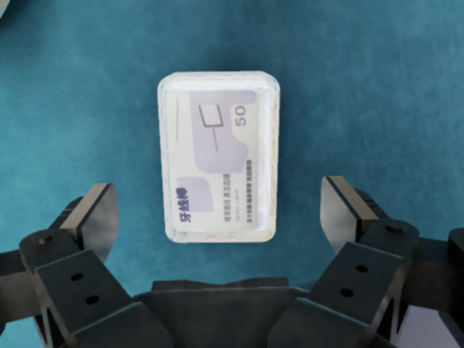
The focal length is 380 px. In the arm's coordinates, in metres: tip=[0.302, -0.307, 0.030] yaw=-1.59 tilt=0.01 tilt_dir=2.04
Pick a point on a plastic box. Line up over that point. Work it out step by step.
Plastic box: at (213, 147)
Going straight down, the gripper lands at: (219, 164)
Gap right in the picture ≈ -0.003 m
Gap up in the picture ≈ 0.009 m
Picture right, in the arm's axes = (cos(yaw), sin(yaw)) = (cos(-1.59), sin(-1.59)) = (-0.019, -1.000)
Picture up, in the arm's axes = (-sin(yaw), cos(yaw)) = (1.000, -0.019)
Move = gap right · picture right + gap up · picture up = -0.003 · (-0.019, -1.000) + 0.009 · (1.000, -0.019) = (0.009, 0.003) m
New position = tip + move = (0.302, -0.307) + (0.009, 0.003) = (0.311, -0.304) m
Length of the move = √(0.009² + 0.003²) = 0.009 m
Lined up before moving (within 0.02 m)? 0.009 < 0.02, so yes
